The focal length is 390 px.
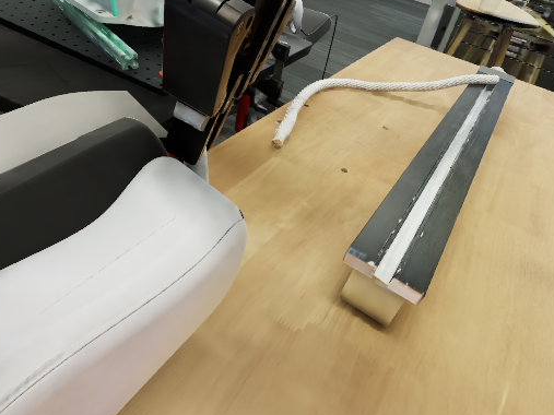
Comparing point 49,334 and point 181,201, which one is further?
point 181,201

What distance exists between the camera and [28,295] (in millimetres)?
139

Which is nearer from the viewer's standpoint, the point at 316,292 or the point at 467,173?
the point at 316,292

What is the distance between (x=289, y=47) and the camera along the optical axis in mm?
712

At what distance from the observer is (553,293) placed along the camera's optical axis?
0.411 m

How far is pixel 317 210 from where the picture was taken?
1.457 feet

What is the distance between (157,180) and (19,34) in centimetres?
65.9

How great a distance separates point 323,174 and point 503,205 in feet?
0.796

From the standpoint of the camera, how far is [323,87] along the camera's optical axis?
0.684 m

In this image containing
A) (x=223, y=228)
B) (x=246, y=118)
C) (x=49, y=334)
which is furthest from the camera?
(x=246, y=118)

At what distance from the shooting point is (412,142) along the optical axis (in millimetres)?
603

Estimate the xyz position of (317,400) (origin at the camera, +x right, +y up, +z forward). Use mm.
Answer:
(29, -138, 288)

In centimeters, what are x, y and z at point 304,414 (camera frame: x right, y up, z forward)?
(1.9, -14.4, 27.9)

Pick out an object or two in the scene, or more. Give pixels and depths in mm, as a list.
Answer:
- stool [470, 3]: 1580 mm
- white rope [476, 78]: 673 mm
- black slotted rail [428, 194]: 420 mm

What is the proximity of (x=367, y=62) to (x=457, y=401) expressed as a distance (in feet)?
2.322

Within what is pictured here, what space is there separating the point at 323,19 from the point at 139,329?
1708 millimetres

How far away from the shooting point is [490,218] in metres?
0.489

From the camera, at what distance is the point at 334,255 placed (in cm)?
39.7
